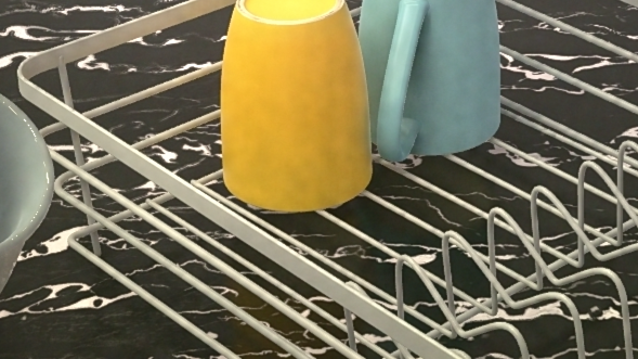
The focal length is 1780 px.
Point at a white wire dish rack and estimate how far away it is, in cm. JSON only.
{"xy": [368, 312], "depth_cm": 70.0}
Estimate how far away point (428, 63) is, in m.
0.959
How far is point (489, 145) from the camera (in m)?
1.044
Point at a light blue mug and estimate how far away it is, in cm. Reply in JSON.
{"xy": [415, 106], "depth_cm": 97.0}
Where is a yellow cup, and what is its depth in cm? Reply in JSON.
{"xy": [269, 120], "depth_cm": 91.2}
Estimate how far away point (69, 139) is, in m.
1.055
